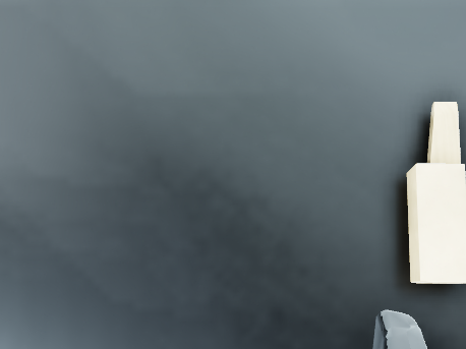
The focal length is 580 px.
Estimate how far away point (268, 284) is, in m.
0.173
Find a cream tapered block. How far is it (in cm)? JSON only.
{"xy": [438, 234], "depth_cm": 16.1}
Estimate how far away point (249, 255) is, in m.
0.175
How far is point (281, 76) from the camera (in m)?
0.185
